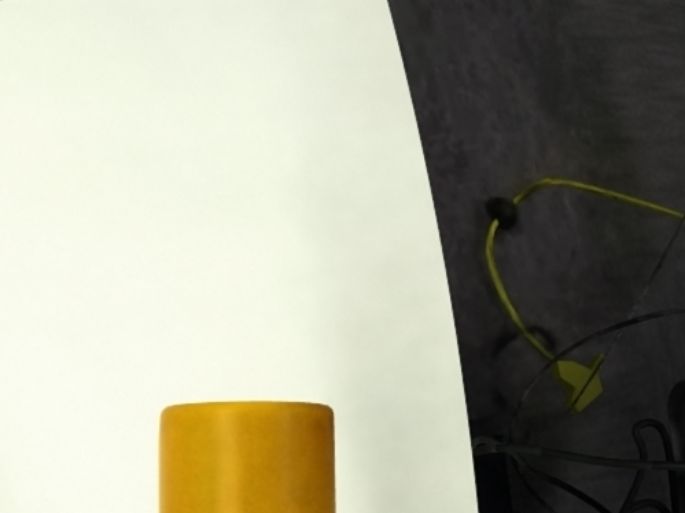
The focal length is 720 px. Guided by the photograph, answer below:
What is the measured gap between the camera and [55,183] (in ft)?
1.05

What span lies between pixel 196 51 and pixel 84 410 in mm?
187

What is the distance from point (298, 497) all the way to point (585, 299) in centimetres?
114.4

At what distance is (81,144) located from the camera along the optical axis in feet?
1.08

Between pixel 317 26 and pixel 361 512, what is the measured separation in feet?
0.79

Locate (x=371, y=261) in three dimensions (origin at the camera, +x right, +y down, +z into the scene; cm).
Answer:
(1.3, 0.2, 33.1)

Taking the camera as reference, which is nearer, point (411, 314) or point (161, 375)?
point (161, 375)

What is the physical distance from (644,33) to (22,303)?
1.45m

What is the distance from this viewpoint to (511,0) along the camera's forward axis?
4.504 feet

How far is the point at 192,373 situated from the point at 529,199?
102.0 cm

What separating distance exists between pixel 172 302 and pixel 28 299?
0.218ft

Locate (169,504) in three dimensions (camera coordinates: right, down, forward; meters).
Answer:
(-0.032, 0.048, 0.130)

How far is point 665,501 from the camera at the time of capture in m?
1.10

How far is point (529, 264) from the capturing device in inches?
47.03

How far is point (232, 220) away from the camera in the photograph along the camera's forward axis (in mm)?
327

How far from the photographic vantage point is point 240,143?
34.0cm

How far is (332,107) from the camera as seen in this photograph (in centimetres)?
35.3

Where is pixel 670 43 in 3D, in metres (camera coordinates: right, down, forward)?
(0.716, -0.459, 1.411)

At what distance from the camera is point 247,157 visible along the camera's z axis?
0.34m
